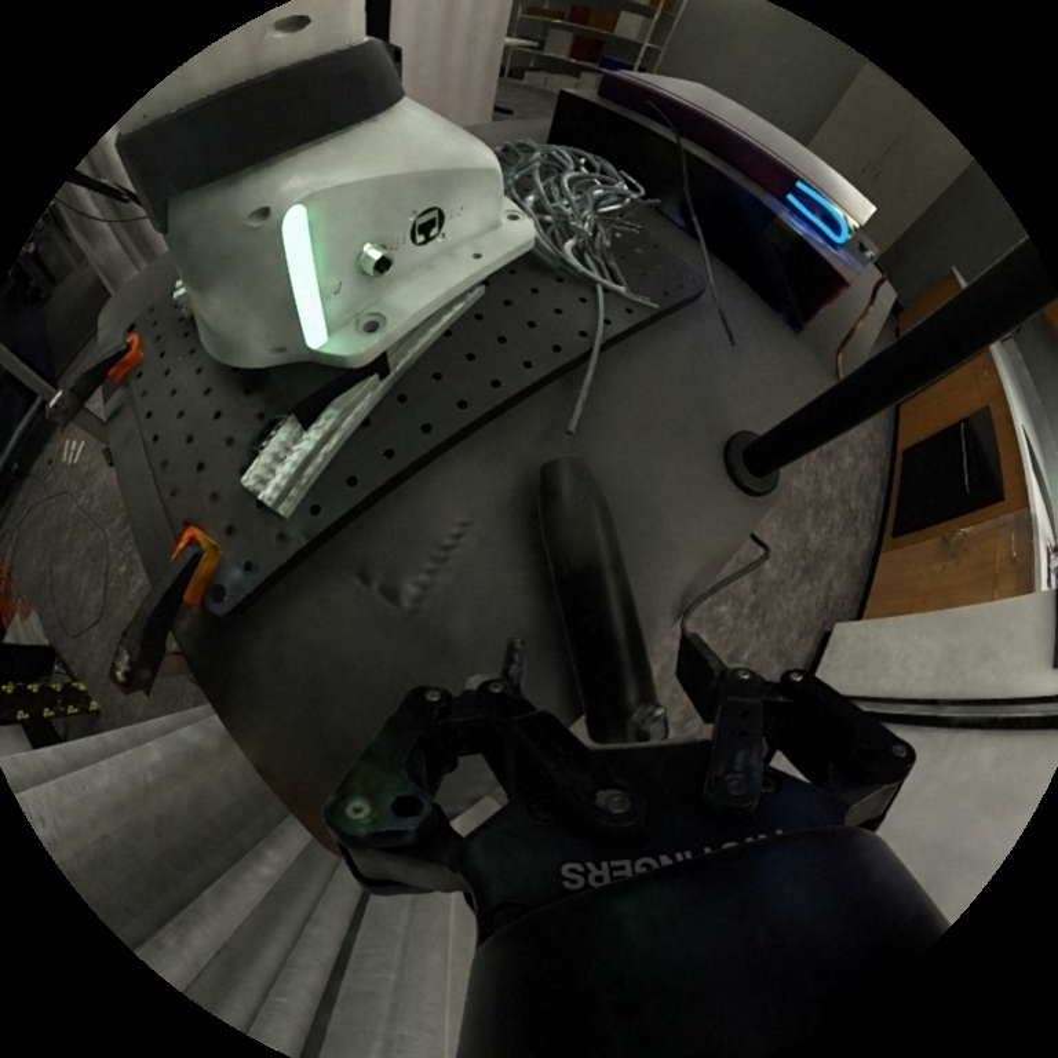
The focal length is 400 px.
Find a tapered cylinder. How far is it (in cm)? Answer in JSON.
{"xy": [606, 699], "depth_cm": 17.5}
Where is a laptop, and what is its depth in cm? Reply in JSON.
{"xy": [809, 177], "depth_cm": 22.7}
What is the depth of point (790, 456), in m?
0.215
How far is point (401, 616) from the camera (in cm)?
20.3
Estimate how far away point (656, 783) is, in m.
0.073
